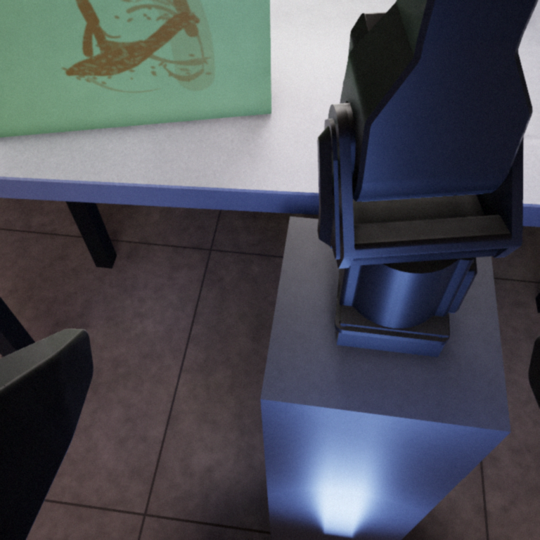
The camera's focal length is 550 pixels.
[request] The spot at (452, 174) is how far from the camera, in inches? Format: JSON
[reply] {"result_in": 9.5}
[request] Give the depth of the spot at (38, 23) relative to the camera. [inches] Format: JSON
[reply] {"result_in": 14.7}
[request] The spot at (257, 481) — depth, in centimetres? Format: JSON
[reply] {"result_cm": 101.0}
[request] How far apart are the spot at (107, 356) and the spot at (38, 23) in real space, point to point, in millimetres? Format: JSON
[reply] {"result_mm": 885}
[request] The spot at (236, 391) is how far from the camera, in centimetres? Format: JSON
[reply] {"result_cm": 111.2}
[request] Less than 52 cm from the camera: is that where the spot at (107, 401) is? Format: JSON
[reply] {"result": false}
